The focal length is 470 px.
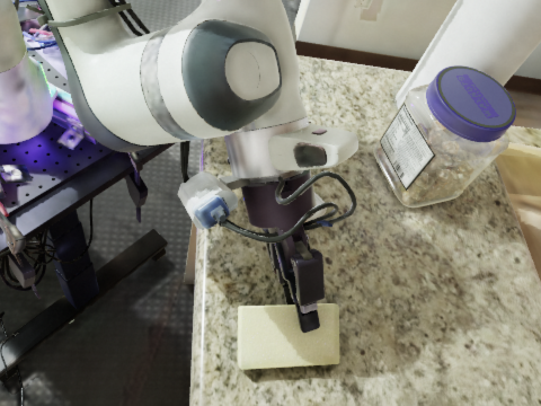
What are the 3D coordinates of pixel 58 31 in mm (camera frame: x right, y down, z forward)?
(-180, -145, 399)

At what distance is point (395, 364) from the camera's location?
0.569 metres

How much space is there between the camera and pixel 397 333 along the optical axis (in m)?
0.591

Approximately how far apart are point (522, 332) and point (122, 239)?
4.274 ft

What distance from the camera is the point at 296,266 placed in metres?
0.449

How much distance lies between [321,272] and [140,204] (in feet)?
2.052

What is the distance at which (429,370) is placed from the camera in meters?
0.574

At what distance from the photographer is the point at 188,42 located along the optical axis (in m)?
0.347

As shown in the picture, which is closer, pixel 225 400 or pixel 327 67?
pixel 225 400

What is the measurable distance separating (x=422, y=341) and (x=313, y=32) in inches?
73.91

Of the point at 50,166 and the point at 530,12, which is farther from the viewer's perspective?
the point at 50,166

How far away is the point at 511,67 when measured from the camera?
661mm

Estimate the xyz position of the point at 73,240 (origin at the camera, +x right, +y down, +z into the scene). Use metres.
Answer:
(-0.455, 0.087, 1.090)

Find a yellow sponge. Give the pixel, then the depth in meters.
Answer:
[269, 349], 0.518 meters

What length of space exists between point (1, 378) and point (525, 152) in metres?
1.422

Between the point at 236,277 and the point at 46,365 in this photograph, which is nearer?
the point at 236,277

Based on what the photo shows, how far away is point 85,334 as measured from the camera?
143.0 centimetres

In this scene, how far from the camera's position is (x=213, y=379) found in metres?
0.515
